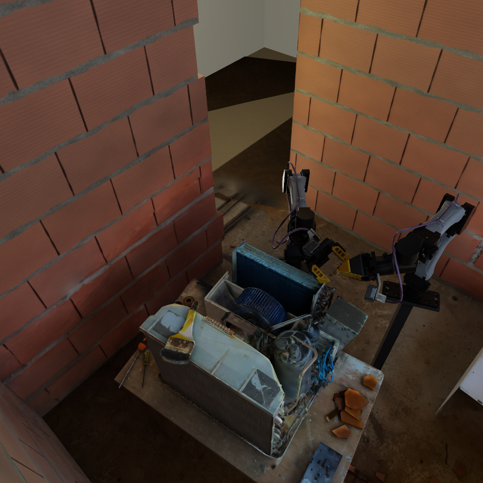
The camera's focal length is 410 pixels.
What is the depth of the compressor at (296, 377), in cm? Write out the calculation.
Real size ≈ 26.4 cm
Opposite edges: (293, 329), (300, 418)
Size in the image = √((300 - 293)² + (418 - 329)²) = 89 px
Distance from the camera = focal length · real size / size in the image = 410 · 26.4 / 89 = 121.6 cm
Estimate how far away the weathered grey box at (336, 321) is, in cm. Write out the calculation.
Real size ≈ 11.3 cm
Opposite edges: (326, 312), (354, 337)
Size in the image = √((354 - 326)² + (337 - 312)²) = 38 px
Distance from the camera = focal length · real size / size in the image = 410 · 11.3 / 38 = 121.9 cm
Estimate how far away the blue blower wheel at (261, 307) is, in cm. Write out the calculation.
Real size ≈ 10.7 cm
Opposite edges: (253, 322), (269, 294)
Size in the image = √((269 - 253)² + (322 - 294)²) = 32 px
Distance from the camera = focal length · real size / size in the image = 410 · 10.7 / 32 = 137.1 cm
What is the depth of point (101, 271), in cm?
178.0
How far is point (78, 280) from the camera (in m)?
1.700
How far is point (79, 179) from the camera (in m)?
1.451
